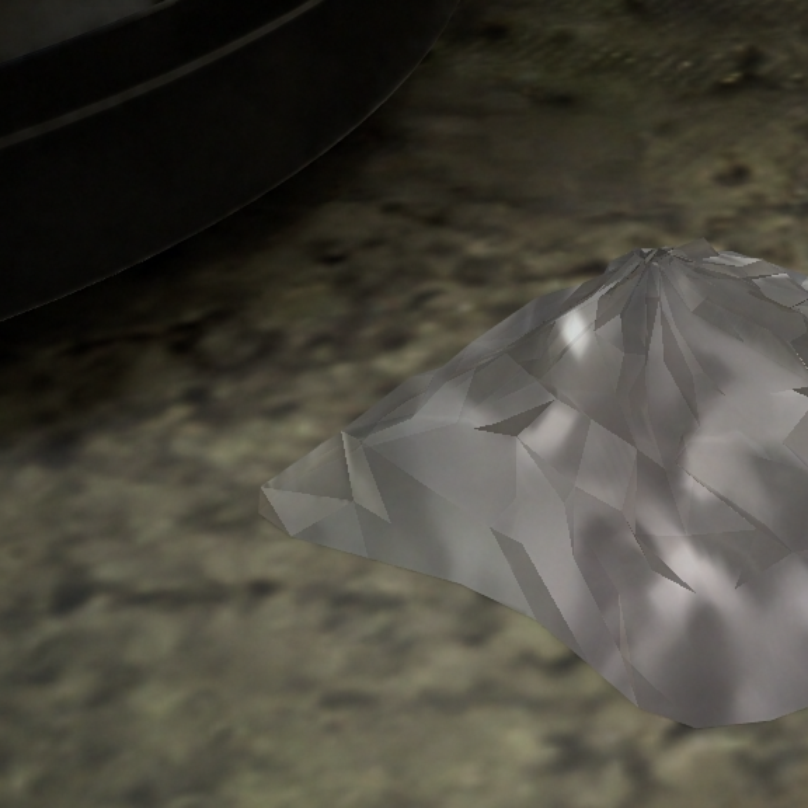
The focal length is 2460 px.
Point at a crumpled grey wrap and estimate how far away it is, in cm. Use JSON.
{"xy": [615, 427], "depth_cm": 25.0}
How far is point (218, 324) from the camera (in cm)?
29.9
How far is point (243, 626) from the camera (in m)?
0.26
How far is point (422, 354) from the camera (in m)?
0.29
